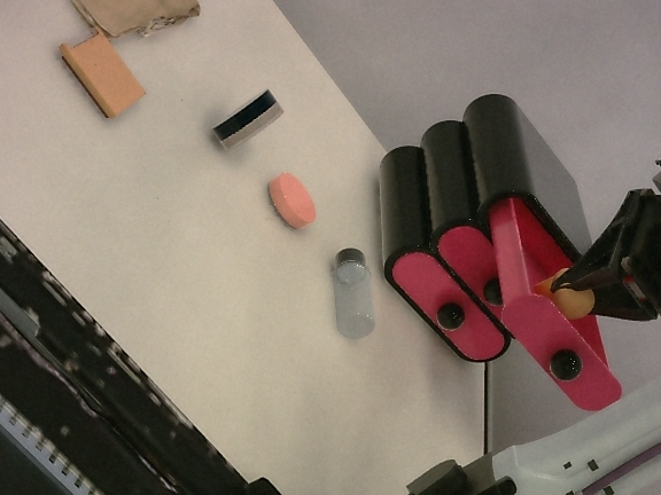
From the camera, how far is the drawer box at column 466, row 237? [cm] Round it. Answer in JSON.
Answer:
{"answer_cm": 119}
Compute the norm of the vector from the drawer box at column 466, row 237 to the translucent bottle at column 360, row 317. [cm] Round it. Answer in JSON.
Answer:
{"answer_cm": 19}
distance from the point at column 341, row 117 to the point at column 624, row 93? [cm] Round it. Answer in JSON.
Answer:
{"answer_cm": 36}
